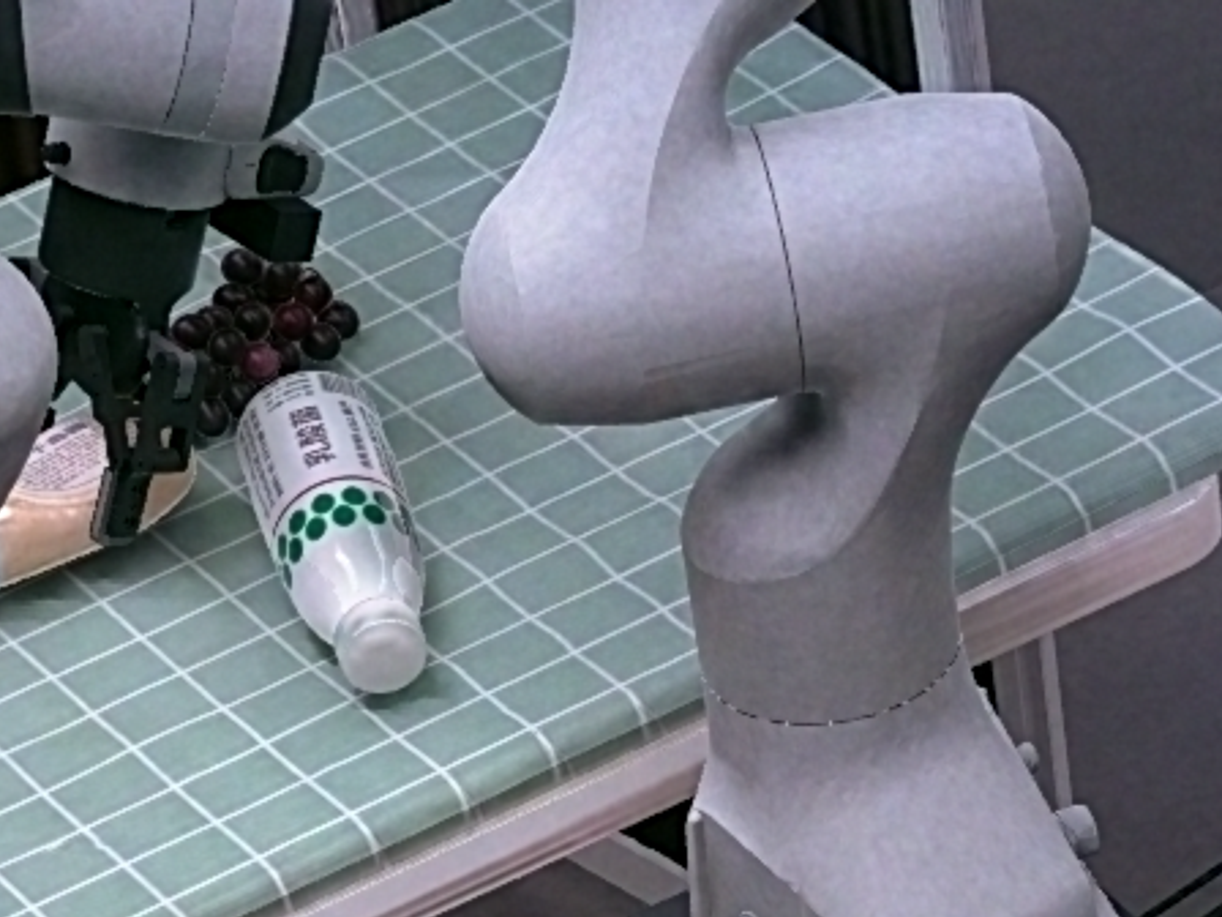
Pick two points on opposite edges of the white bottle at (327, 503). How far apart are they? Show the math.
Actual span ≈ 7.0 cm
Edges: (259, 526), (400, 479)
Span in the image = √((400 - 259)² + (526 - 479)²) = 149 px
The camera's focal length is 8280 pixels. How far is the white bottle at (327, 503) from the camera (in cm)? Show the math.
Depth = focal length × actual span / span in the image = 8280 × 7.0 / 149 = 389.0 cm
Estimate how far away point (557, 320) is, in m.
3.31
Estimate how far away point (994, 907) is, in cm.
343.2
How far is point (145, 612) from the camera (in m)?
3.87
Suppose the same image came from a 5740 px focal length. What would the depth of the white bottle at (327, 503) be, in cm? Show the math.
Depth = focal length × actual span / span in the image = 5740 × 7.0 / 149 = 269.7 cm
